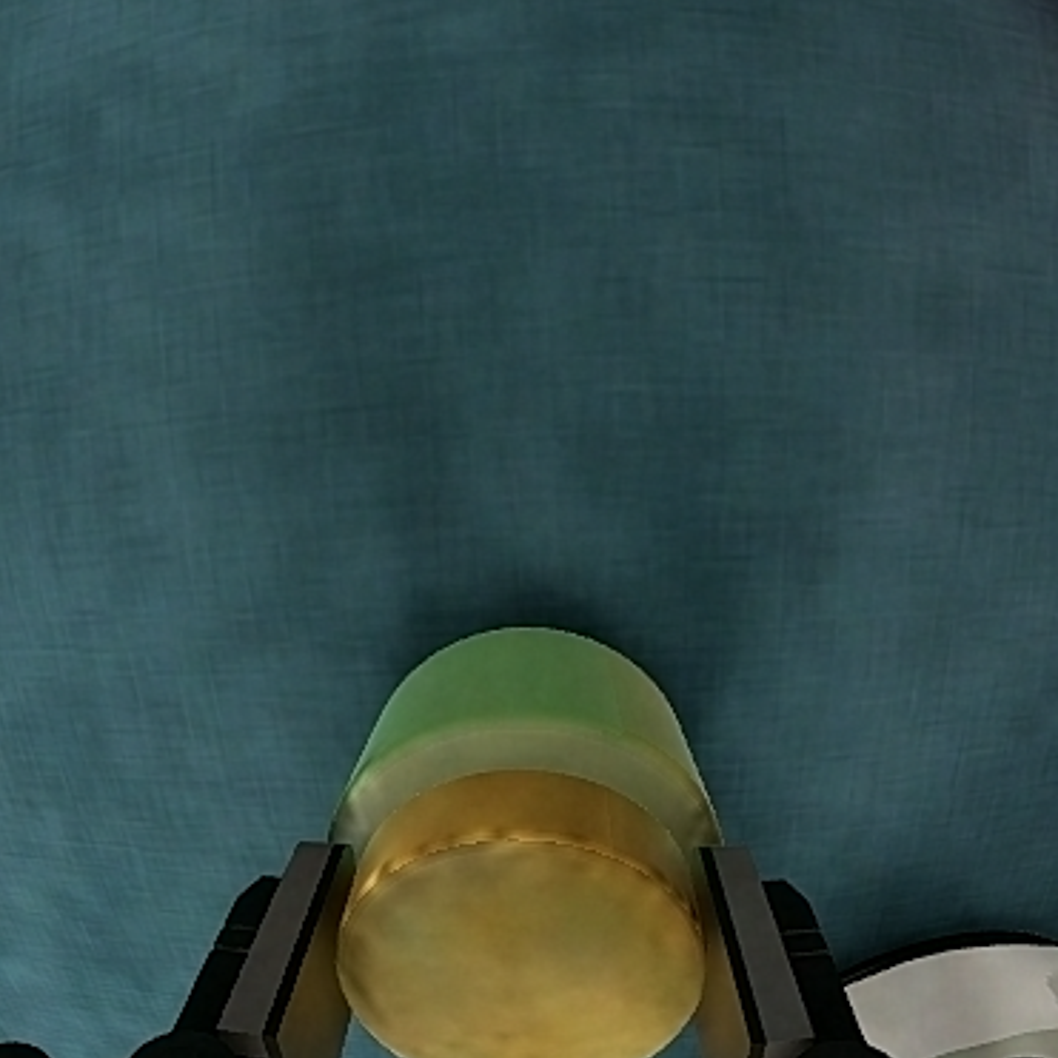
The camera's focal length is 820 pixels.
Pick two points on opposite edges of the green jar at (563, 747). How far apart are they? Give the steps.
Real span ≈ 4.5 cm
Endpoints: (365, 746), (686, 749)
Span in pixels = sqrt((686 - 365)^2 + (749 - 746)^2) = 321 px
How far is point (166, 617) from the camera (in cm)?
14.4
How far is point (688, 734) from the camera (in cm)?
15.2
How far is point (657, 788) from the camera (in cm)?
10.4
